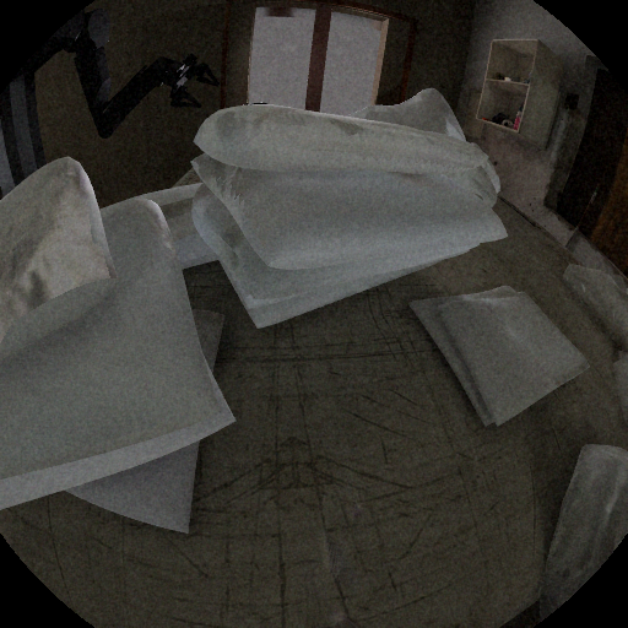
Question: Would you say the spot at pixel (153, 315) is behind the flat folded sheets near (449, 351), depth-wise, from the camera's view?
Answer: No.

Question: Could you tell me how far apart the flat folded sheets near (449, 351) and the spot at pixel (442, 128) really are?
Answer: 98.2 cm

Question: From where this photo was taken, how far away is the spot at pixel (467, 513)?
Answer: Approximately 18.1 cm.

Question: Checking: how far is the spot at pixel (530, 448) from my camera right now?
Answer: Somewhere near 22.7 cm.

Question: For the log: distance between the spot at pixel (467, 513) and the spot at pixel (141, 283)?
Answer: approx 34.2 cm

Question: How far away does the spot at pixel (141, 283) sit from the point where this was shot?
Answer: Looks like 13.0 cm.

